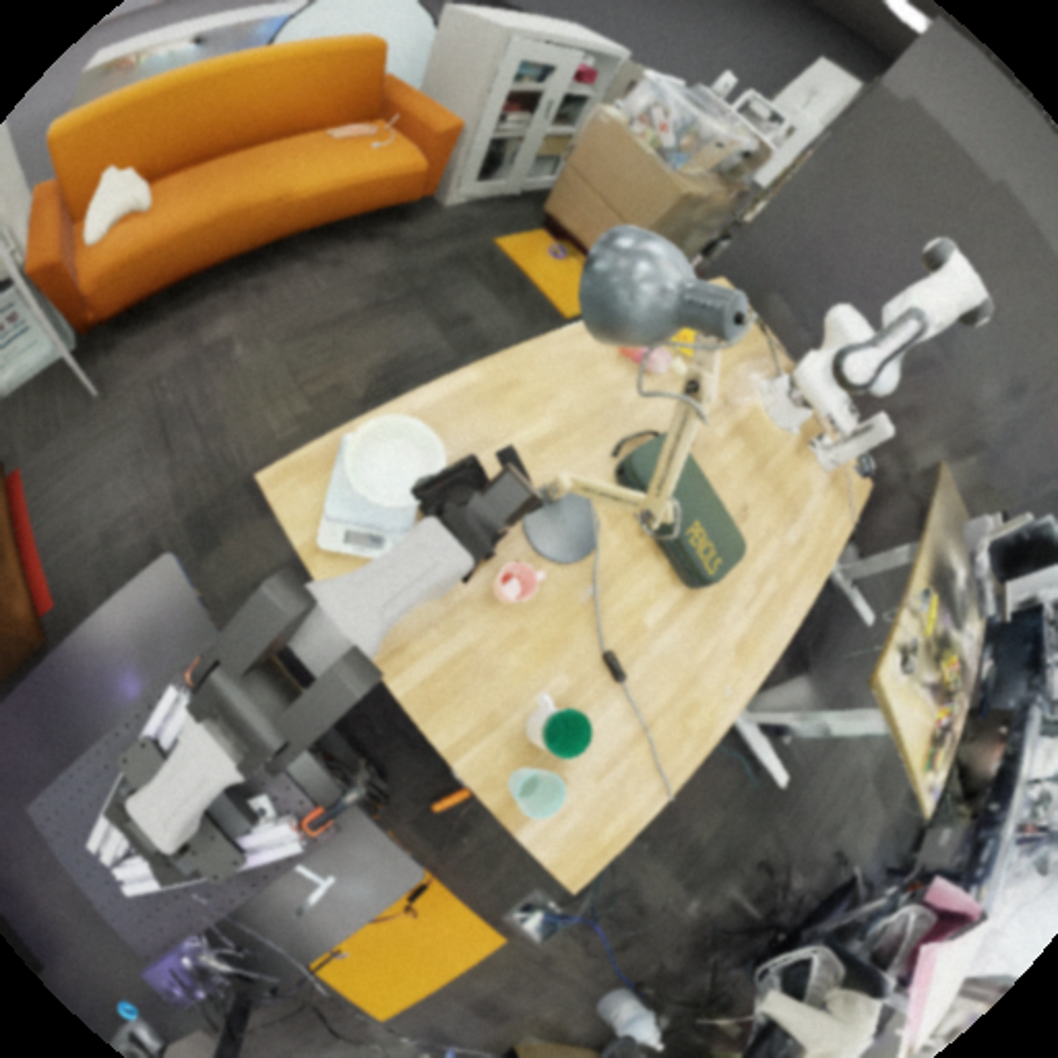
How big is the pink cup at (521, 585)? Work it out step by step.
Physical span ~ 6.6 cm
Edge pixels: (498, 575), (534, 591)
Span in pixels = sqrt((534 - 498)**2 + (591 - 575)**2) = 39 px
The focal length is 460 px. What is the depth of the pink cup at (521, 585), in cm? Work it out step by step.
Distance = focal length * physical span / span in pixels = 460 * 6.6 / 39 = 77.8 cm
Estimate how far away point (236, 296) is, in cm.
147.0
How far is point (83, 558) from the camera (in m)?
1.019
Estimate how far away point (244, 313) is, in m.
1.464
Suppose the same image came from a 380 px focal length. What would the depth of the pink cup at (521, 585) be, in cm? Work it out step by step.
Distance = focal length * physical span / span in pixels = 380 * 6.6 / 39 = 64.3 cm
